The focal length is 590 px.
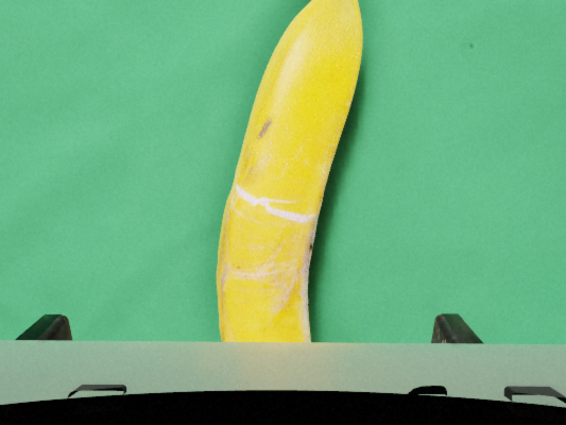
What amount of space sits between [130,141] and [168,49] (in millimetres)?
37

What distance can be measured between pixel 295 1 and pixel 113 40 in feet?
0.224

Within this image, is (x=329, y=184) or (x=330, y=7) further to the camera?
(x=329, y=184)

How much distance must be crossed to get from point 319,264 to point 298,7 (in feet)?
0.311

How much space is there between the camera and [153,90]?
0.714 feet

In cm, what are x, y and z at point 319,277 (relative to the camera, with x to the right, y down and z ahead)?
(1.4, 2.5, 22.4)

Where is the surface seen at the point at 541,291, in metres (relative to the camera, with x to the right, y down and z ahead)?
(0.098, 0.030, 0.223)

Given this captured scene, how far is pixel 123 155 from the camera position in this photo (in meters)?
0.220

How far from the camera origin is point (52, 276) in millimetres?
226

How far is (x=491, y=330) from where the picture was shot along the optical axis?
0.225 metres

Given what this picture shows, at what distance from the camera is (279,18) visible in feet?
0.703

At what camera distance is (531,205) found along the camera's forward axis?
22.0 cm

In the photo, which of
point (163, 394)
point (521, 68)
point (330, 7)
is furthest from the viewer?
point (521, 68)

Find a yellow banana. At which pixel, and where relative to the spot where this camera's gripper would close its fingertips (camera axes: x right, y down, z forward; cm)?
(280,162), offset (0.7, -4.8, 4.5)

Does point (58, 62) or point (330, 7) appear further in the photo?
point (58, 62)

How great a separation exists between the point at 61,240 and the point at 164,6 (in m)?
0.095

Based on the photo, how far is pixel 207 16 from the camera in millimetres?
215

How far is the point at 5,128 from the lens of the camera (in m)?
0.221
